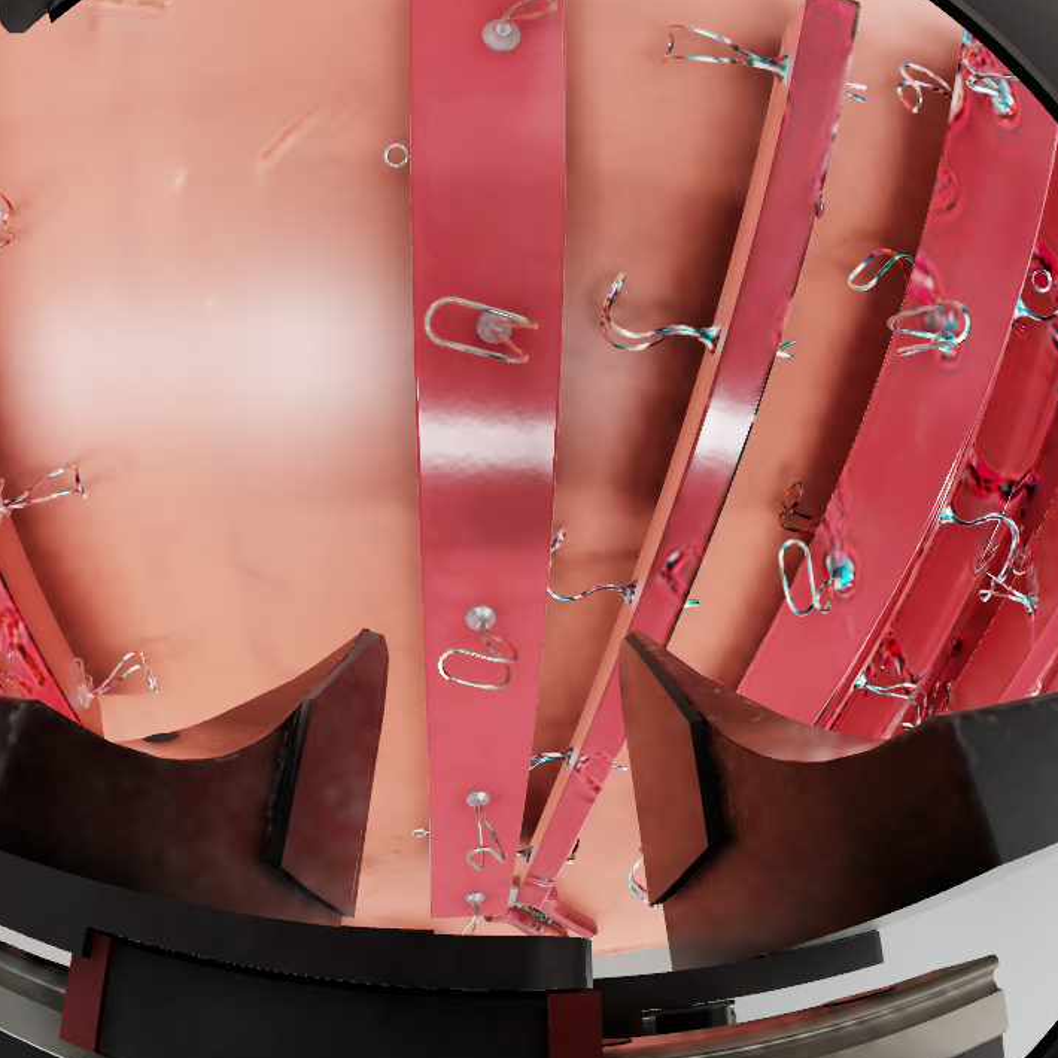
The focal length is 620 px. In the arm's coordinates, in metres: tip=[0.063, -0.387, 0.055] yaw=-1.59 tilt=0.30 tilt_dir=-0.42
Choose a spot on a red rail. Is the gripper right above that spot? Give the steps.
Red rail: at (939, 382)
Going straight down, the gripper lands at: (480, 521)
Offset right in the image ~ 0.145 m
Offset up in the image ~ 0.052 m
Image right, in the arm's axes = (cos(yaw), sin(yaw)) = (cos(-1.59), sin(-1.59)) = (-0.019, -1.000)
Image up, in the arm's axes = (-sin(yaw), cos(yaw)) = (1.000, -0.019)
Move = offset right * image right + offset up * image up = 0.145 * (-0.019, -1.000) + 0.052 * (1.000, -0.019) = (0.049, -0.146) m
Target = tip + move = (0.063, -0.387) + (0.049, -0.146) = (0.112, -0.533) m
Distance to move = sqrt(0.049**2 + (-0.146)**2) = 0.154 m
Lined up (within 0.02 m)? 0.154 >= 0.02, so no
